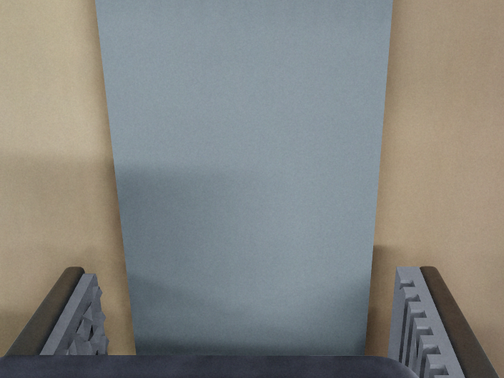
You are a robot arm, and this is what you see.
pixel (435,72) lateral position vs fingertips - Right: 3.3 centimeters
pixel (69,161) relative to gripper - Left: 3.5 centimeters; up: 2.5 centimeters; forward: 1.6 centimeters
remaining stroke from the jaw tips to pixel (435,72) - 1.6 centimeters
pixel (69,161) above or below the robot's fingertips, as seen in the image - Above
